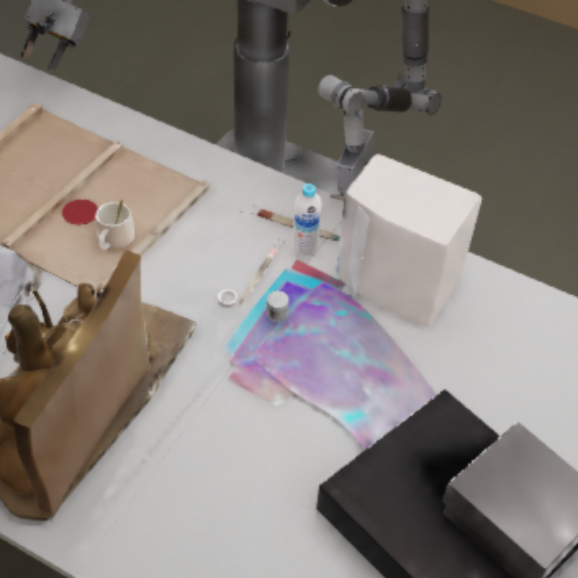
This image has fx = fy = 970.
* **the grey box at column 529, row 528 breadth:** 0.8 ft
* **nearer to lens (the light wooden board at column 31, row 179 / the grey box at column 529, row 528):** the grey box
